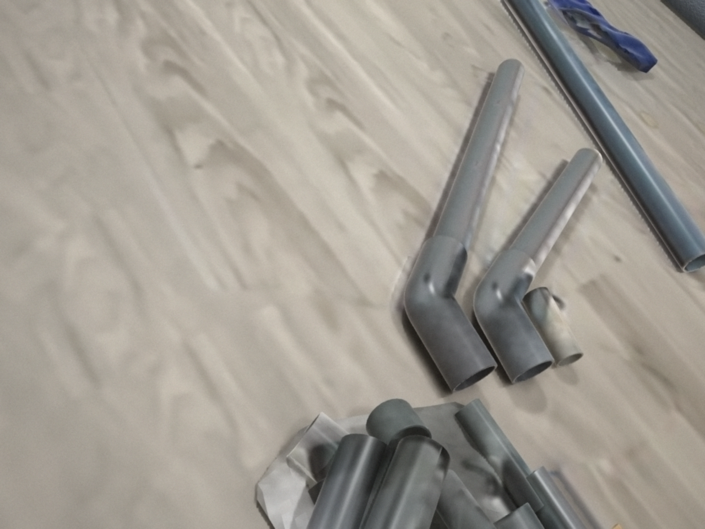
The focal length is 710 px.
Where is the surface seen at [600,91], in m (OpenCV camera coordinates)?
(0.336, -0.234, 0.957)

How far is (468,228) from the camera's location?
25.80 inches

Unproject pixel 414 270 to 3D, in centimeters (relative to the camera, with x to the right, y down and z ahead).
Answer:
(5.3, 0.5, 60.2)

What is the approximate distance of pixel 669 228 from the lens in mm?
846

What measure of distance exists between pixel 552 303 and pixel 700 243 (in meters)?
0.284

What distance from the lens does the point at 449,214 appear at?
0.665m

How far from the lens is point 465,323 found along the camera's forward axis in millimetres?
565

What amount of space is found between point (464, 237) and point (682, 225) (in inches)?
13.79

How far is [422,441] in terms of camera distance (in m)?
0.440

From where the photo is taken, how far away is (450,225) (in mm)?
651

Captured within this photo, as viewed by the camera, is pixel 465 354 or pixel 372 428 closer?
pixel 372 428

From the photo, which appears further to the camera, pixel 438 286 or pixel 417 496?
pixel 438 286

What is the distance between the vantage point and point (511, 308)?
1.981 feet

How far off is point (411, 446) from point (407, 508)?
0.044 m

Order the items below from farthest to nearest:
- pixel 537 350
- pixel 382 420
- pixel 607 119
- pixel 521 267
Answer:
pixel 607 119 > pixel 521 267 > pixel 537 350 > pixel 382 420

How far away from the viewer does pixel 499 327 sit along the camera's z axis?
1.969 ft

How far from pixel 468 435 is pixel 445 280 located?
0.126 metres
